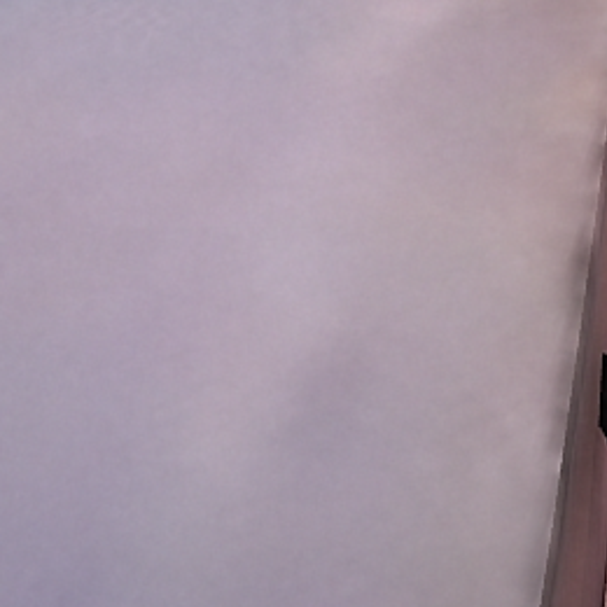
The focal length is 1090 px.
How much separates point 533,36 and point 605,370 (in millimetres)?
43

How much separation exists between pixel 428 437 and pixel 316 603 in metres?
0.020

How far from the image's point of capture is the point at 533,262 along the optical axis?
0.120m

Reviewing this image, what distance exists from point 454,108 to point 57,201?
59 mm

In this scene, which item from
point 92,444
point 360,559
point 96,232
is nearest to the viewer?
point 360,559

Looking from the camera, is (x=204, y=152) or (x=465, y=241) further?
(x=204, y=152)

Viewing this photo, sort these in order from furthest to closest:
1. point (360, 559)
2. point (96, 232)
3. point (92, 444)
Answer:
point (96, 232), point (92, 444), point (360, 559)

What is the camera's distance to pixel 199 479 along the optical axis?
0.388 ft

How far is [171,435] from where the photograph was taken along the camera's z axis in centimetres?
12.3

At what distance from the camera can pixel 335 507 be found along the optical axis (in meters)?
0.110

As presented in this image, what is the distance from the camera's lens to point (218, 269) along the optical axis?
0.445 feet

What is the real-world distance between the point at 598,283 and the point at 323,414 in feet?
0.111

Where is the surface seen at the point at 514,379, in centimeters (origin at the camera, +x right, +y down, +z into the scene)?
(2.1, 0.7, 11.2)

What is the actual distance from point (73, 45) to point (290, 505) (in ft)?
0.330

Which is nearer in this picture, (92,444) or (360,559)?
(360,559)

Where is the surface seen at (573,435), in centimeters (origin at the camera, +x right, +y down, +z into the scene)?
(2.6, 1.2, 10.9)

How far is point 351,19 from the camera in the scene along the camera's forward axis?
0.156 metres

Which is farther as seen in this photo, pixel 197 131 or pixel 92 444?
pixel 197 131

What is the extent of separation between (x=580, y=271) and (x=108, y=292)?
59 mm

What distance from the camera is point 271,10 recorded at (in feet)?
0.539

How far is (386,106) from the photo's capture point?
5.61 inches

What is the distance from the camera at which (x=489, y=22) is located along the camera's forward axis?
0.146 metres

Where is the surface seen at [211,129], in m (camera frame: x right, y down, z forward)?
(-0.013, -0.025, 0.152)
